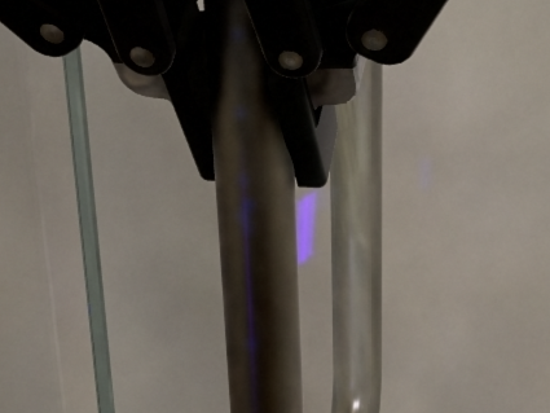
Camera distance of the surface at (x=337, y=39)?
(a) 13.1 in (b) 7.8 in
b
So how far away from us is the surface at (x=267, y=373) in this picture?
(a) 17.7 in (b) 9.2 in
b
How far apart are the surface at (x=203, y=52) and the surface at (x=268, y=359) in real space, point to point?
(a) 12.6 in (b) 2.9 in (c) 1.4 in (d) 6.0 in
b
